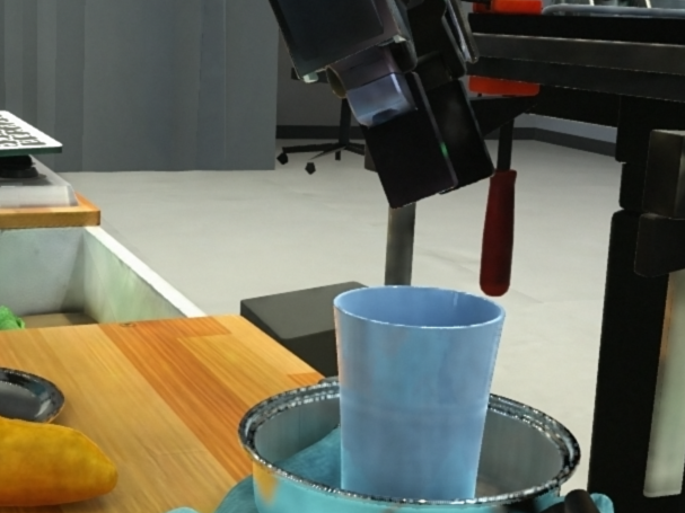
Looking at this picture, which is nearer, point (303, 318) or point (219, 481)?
point (219, 481)

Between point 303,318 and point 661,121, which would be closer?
point 661,121

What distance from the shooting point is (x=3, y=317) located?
81.0cm

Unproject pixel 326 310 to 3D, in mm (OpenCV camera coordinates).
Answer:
(-28, 96, 2018)

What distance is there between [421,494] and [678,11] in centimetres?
43.4

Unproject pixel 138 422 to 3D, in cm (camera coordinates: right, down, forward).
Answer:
(-7.9, 6.4, 44.2)

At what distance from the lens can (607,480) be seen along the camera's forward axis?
0.687 metres

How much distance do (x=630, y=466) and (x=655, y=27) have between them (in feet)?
0.843

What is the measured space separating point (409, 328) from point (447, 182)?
59 mm

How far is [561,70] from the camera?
1.976ft

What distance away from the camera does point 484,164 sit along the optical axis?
411mm

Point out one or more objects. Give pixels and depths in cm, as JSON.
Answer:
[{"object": "light blue cup", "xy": [398, 421], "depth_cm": 31.4}]

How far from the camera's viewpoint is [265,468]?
1.004 ft

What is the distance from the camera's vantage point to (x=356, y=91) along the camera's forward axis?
336 mm

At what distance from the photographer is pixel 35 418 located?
0.427 meters

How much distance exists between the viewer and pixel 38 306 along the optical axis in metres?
0.889

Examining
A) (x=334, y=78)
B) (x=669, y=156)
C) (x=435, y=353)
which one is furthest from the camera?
(x=669, y=156)

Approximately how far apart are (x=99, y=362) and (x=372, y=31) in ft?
0.831
